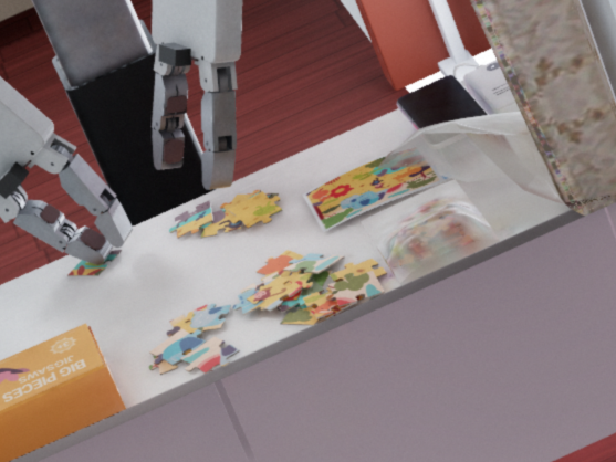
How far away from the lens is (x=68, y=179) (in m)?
4.363

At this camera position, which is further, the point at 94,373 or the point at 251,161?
the point at 251,161

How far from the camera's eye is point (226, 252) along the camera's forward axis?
4337 mm

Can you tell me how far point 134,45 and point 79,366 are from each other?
829 mm

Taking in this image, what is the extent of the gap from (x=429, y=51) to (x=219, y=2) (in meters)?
1.968

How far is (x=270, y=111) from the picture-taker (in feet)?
20.904

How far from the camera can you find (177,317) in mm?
4228

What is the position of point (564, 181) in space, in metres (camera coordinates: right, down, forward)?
(0.306, -0.059, 4.095)

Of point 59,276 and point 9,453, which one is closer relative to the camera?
point 9,453

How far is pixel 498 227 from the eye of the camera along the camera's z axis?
13.588 feet

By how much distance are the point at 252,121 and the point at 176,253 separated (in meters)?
1.993

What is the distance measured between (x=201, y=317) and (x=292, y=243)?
17.1 cm

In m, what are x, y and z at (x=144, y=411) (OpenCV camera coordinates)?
(-0.195, 0.216, 4.088)

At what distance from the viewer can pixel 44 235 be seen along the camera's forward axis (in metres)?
4.426

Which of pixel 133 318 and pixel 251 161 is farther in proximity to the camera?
pixel 251 161

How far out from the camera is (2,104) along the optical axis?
14.201 feet

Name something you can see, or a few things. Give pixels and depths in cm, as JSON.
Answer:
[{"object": "clear plastic bag", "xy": [405, 233], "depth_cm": 413.9}, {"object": "orange puzzle box", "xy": [58, 396], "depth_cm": 405.4}]

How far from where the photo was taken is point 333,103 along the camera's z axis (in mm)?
6304
